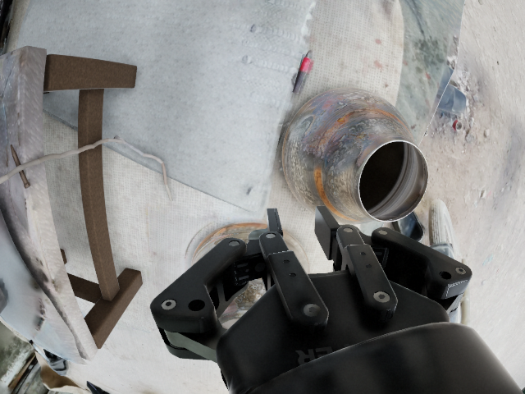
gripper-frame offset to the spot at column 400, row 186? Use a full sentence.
The hand-frame displacement from the fingertips to the spot at column 400, row 186 is 263 millimetres right, 57 millimetres down and 260 millimetres forward.
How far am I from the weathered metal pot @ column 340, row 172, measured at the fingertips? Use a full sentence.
The gap between the jaw tips and the weathered metal pot @ column 340, row 172 is about 172 millimetres.
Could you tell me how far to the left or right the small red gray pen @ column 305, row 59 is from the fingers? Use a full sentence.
The horizontal offset in the image from the tool tip to the small red gray pen is 60 millimetres right.
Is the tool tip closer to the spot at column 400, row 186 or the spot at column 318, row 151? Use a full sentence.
Of the spot at column 400, row 186 and the spot at column 318, row 151, the fingers are closer to the spot at column 318, row 151.
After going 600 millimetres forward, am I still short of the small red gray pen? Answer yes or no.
no
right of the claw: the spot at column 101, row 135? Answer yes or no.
no
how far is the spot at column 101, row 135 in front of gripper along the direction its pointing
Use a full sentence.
Looking down the gripper's axis, the fingertips are behind the spot at column 101, row 135 by 208 millimetres.
